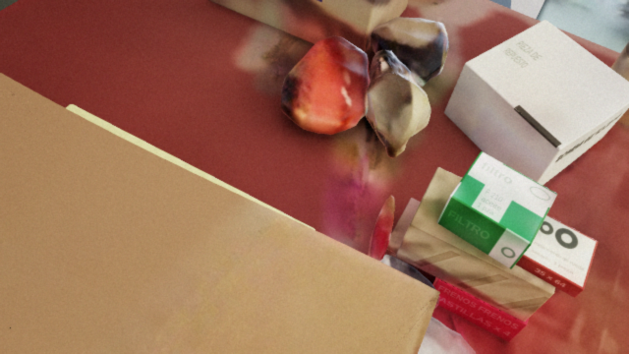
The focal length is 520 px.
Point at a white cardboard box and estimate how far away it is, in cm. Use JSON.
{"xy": [568, 102], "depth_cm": 70.0}
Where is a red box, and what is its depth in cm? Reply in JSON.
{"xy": [473, 304], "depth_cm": 57.4}
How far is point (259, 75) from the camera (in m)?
0.833
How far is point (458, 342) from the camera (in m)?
0.513
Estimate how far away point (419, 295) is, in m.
0.393
